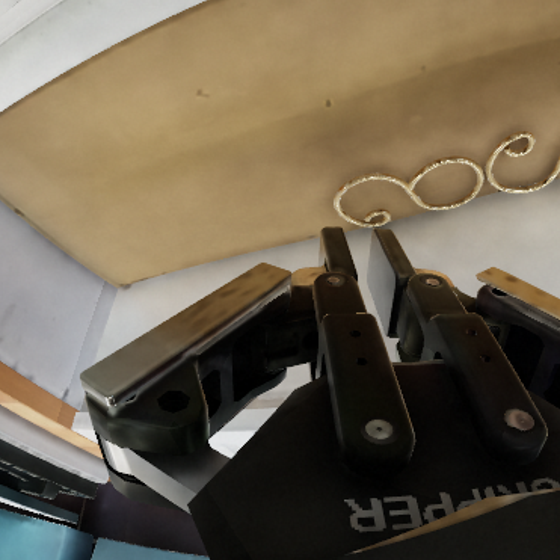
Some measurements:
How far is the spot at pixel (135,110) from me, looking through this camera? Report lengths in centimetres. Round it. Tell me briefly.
Close to 17 centimetres.
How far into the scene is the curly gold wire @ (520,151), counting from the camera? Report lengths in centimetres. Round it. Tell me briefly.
I'd say 18 centimetres.
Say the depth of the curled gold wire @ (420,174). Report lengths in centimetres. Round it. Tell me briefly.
It's about 19 centimetres away.
